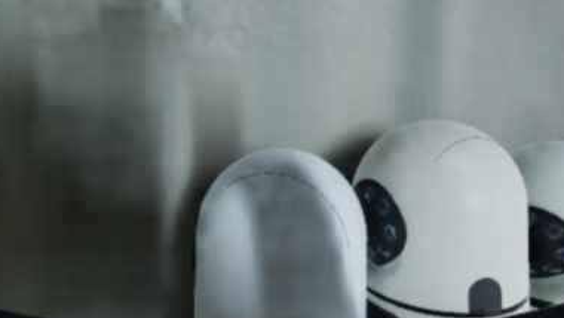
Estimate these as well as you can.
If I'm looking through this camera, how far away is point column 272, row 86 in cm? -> Approx. 16 cm
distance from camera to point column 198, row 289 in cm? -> Approx. 11 cm
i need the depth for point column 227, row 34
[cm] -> Approx. 15 cm
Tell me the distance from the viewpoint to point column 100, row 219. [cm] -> Approx. 15 cm
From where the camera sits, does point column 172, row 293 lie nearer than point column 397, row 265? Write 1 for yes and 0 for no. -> 0
